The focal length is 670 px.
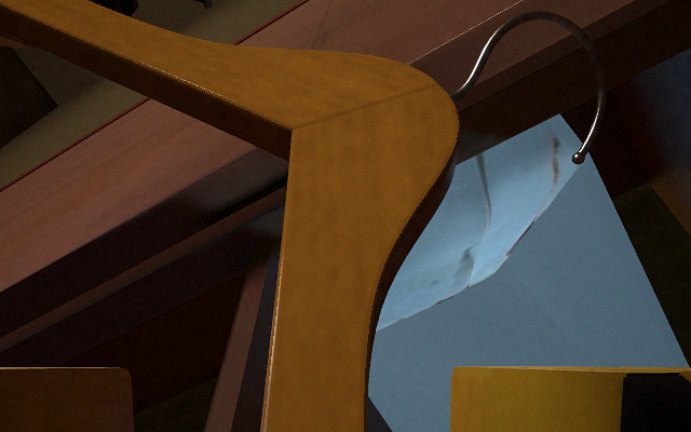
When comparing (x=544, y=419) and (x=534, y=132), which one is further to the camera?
(x=534, y=132)

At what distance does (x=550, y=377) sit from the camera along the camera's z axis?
0.061 meters

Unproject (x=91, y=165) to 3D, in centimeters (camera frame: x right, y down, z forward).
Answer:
(-28.8, -5.7, 76.0)

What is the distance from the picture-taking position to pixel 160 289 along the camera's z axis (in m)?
0.467

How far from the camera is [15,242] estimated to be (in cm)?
60.8

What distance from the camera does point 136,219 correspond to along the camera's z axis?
43.3cm

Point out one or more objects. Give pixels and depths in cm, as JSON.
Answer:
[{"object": "brown wooden hanger", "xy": [349, 247], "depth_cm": 16.2}]

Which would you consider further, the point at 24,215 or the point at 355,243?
the point at 24,215

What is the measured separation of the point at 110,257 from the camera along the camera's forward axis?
0.448 meters

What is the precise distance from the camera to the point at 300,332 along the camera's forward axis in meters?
0.146

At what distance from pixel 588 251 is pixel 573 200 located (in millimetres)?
30

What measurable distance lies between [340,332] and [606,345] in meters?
0.272

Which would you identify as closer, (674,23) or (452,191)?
(674,23)

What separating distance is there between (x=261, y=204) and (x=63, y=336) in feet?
0.597

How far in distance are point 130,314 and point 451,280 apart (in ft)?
0.822

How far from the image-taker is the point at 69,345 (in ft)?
1.623

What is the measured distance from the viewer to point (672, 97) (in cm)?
63.5

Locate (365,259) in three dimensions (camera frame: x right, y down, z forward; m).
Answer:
(0.005, 0.010, 0.160)
